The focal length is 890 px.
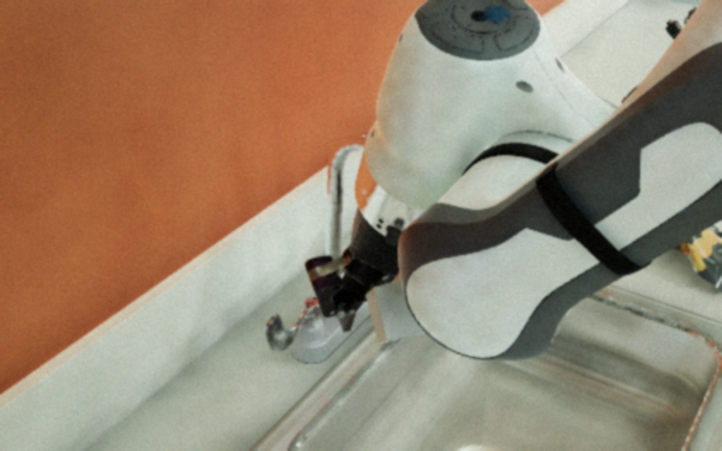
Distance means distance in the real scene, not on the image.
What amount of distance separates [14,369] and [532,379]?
596 mm

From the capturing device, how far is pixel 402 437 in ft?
3.189

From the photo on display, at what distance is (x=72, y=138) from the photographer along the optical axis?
2.290 ft

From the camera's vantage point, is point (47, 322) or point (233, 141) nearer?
point (47, 322)

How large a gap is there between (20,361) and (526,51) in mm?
479

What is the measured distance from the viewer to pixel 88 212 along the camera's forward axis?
73.7 centimetres

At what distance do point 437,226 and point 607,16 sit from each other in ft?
5.000

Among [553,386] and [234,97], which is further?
[553,386]

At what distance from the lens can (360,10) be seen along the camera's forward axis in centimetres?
101.2

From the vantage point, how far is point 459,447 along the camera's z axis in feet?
3.191

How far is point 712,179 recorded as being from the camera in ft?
1.177

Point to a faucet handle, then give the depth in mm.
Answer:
(277,341), 811 mm

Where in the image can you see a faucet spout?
(336, 217)

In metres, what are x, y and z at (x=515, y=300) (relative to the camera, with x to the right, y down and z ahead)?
(0.077, 0.038, 0.449)

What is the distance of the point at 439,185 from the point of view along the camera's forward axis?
568 millimetres

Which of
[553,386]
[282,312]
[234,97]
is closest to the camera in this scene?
[234,97]

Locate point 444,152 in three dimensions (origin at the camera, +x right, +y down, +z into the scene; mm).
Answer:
(50, -43, 536)

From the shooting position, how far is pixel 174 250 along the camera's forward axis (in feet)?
2.794

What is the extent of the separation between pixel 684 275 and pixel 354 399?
0.442 metres
